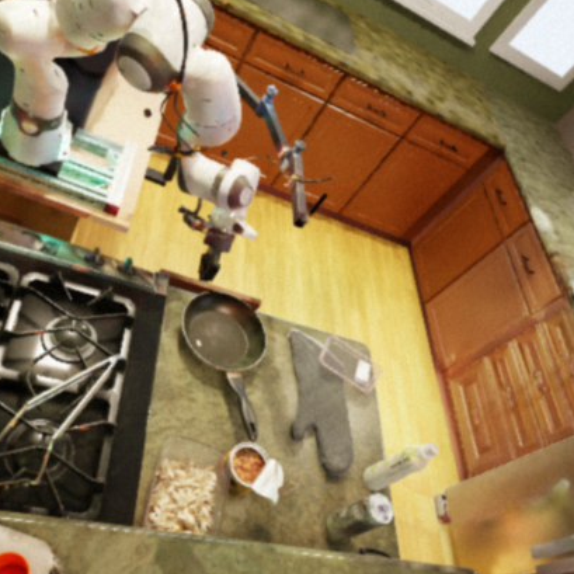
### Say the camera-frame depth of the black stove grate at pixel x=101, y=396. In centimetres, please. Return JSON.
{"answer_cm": 94.0}

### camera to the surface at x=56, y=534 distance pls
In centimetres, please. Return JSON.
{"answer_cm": 65.9}

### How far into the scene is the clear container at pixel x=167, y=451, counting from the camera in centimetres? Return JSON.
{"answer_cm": 94.5}

